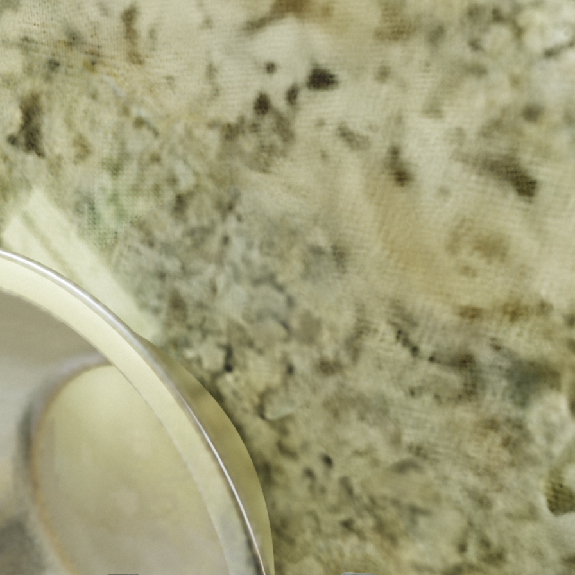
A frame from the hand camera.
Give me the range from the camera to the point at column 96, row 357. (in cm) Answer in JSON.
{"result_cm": 23.9}
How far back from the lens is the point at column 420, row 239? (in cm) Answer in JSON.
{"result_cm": 19.0}
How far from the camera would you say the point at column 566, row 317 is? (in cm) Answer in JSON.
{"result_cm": 17.8}
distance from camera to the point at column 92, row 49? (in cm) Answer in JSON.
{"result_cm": 22.3}
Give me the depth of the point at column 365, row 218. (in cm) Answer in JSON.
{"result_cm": 19.6}
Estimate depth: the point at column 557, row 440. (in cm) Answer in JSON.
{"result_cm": 18.4}
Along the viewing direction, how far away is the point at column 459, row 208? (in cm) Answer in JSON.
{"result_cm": 18.5}
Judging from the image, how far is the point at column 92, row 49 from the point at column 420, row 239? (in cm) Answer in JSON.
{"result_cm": 9.0}
